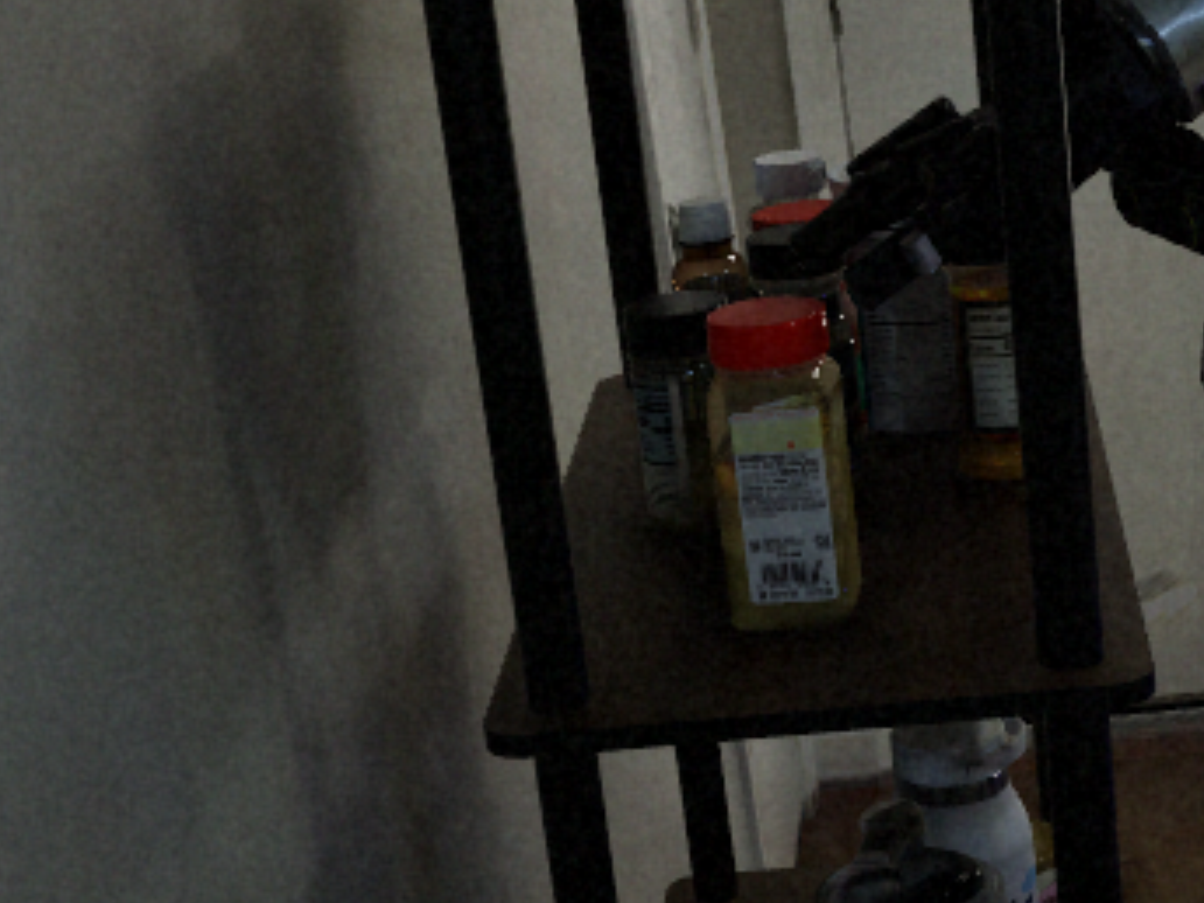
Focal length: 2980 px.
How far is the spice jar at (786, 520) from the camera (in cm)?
140.5
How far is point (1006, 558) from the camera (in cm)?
144.7
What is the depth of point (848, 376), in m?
1.585
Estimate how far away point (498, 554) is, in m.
2.004
